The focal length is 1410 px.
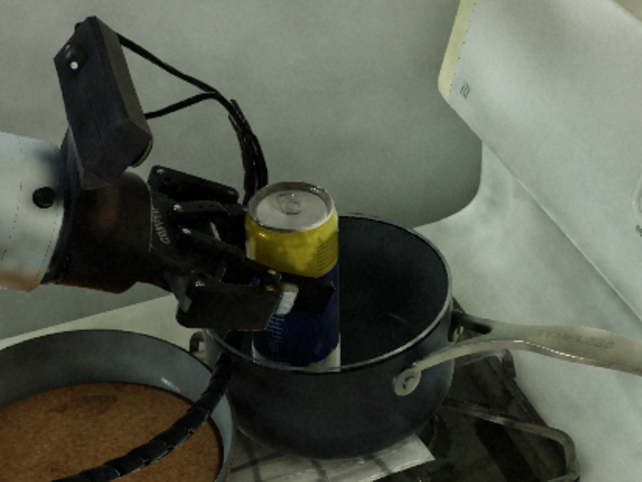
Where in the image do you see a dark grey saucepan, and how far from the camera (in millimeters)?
[387, 389], 858 millimeters

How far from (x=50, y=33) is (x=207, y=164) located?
168mm

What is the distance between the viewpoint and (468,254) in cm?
111.6

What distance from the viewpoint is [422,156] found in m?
1.142

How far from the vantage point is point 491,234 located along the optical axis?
1.117m

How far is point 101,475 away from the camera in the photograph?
0.765 m

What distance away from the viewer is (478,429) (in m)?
0.992

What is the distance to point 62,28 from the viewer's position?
97.1 cm

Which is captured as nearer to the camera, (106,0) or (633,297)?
(633,297)

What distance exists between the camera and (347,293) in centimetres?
100.4

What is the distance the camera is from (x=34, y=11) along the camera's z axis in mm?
957

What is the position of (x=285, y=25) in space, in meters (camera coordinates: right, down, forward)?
(-0.026, -0.157, 1.032)

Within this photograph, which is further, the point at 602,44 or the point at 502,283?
the point at 502,283

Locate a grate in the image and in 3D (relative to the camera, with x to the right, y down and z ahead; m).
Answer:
[572,468], at (0.163, 0.147, 0.916)

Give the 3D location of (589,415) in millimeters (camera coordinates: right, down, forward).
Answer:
(183, 119, 965)

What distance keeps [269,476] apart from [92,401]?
0.431 feet

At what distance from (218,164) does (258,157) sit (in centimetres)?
15.3

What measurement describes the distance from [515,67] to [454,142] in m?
0.184

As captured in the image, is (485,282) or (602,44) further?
(485,282)
